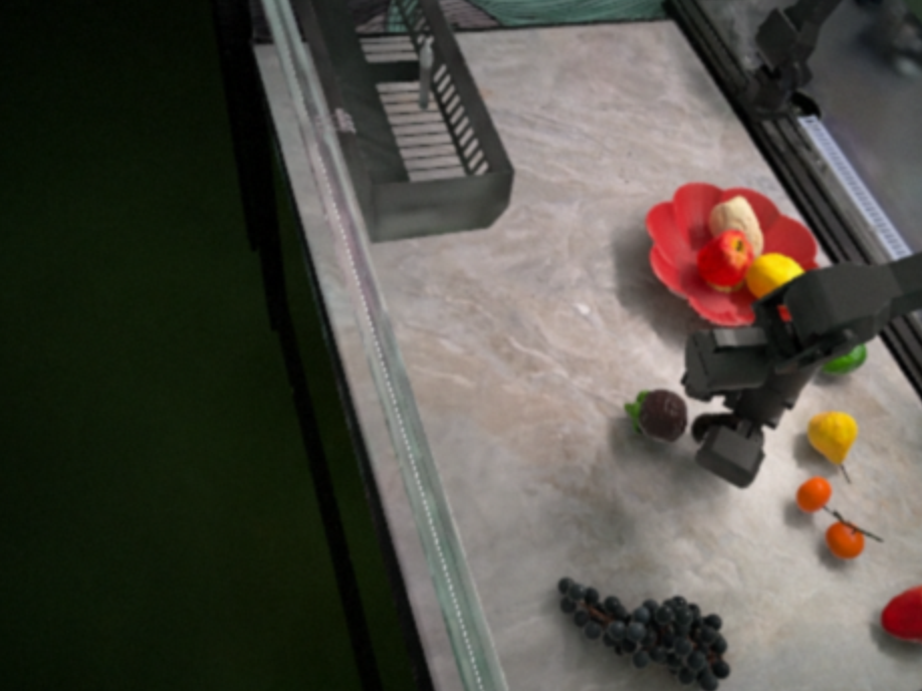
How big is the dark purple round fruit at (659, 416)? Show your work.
Physical size ≈ 6.4 cm
Edge pixels: (630, 416), (686, 416)
Size in the image = 686 - 630 = 56 px
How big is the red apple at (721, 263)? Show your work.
Physical size ≈ 7.6 cm
Edge pixels: (705, 280), (746, 239)
Size in the image = √((746 - 705)² + (280 - 239)²) = 58 px
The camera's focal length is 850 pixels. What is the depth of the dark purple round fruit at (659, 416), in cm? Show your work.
Depth = focal length · physical size / size in the image = 850 · 6.4 / 56 = 97.1 cm
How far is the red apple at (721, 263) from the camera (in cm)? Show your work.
Depth = focal length · physical size / size in the image = 850 · 7.6 / 58 = 111.4 cm
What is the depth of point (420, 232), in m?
0.669
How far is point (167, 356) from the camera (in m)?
1.755
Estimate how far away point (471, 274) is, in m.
1.074
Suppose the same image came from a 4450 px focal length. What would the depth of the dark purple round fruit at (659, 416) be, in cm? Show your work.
Depth = focal length · physical size / size in the image = 4450 · 6.4 / 56 = 508.6 cm
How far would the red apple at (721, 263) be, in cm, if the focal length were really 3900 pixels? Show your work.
Depth = focal length · physical size / size in the image = 3900 · 7.6 / 58 = 511.0 cm
